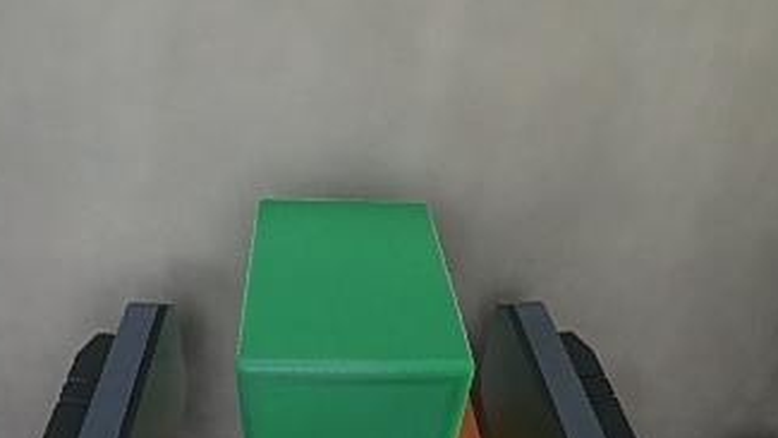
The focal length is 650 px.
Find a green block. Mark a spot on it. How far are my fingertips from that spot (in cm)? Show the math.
Where the fingertips would meet: at (336, 361), depth ≈ 10.2 cm
Green block: at (331, 341), depth ≈ 7.6 cm
Forward = object depth - fingertip depth = 7.6 - 10.2 = -2.6 cm
Right of the fingertips ≈ -0.2 cm
Down from the fingertips ≈ -1.0 cm
Total distance = sqrt(forward^2 + right^2 + down^2) = sqrt((-2.6)^2 + (-0.2)^2 + (-1.0)^2) = 2.8 cm
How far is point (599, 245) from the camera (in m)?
0.112
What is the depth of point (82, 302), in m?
0.118
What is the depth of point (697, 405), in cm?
13.5
